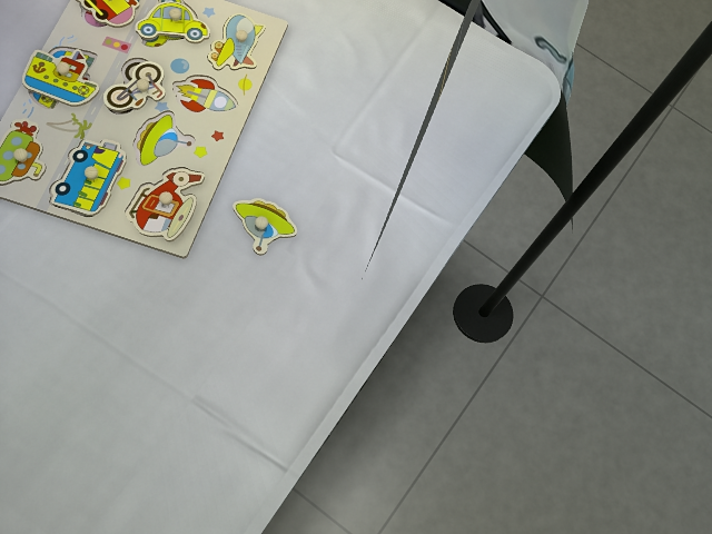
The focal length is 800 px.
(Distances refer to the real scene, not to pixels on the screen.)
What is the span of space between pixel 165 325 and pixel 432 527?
851 millimetres

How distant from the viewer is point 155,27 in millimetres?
839

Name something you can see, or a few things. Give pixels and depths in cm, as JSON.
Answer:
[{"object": "wooden vehicle puzzle board", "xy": [181, 118], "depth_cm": 80.5}]

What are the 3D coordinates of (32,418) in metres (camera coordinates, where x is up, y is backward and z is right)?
(-0.130, -0.681, -0.276)

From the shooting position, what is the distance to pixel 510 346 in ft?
5.114

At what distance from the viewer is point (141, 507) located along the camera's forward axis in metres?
0.665

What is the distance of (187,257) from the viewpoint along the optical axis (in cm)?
75.5

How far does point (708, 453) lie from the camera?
60.10 inches

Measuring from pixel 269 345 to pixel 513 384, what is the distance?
897 millimetres

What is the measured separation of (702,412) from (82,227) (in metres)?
1.274

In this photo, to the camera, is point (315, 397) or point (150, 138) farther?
point (150, 138)

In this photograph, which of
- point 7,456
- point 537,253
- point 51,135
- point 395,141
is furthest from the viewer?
point 537,253

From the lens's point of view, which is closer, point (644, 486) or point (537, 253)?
point (537, 253)

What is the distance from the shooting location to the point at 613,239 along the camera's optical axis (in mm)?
1681

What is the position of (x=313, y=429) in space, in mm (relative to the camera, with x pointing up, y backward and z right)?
(-145, -708, -38)

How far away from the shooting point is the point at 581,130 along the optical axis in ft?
5.834

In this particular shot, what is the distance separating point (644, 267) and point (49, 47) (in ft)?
4.162

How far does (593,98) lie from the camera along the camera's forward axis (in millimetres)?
1817
